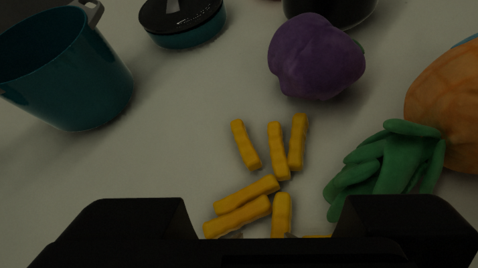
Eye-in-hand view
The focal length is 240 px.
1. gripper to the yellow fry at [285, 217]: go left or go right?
The yellow fry at [285, 217]? right.
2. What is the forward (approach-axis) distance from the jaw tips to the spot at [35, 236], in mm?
41 millimetres in the pointing direction.
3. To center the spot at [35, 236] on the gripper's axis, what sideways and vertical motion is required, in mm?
The alignment correction needed for the spot at [35, 236] in the tool frame is 197 millimetres left and 49 millimetres down.
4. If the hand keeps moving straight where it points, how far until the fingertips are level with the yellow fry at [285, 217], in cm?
About 1.7 centimetres, forward only.
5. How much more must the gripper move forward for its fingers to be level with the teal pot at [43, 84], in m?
That'd be 0.098 metres.
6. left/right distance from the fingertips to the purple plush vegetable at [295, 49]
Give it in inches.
About 1.0 inches right, I think.
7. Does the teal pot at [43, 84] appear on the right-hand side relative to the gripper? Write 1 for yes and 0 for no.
0
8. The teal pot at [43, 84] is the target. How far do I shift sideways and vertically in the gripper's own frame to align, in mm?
It's 187 millimetres left and 71 millimetres up in the gripper's frame.
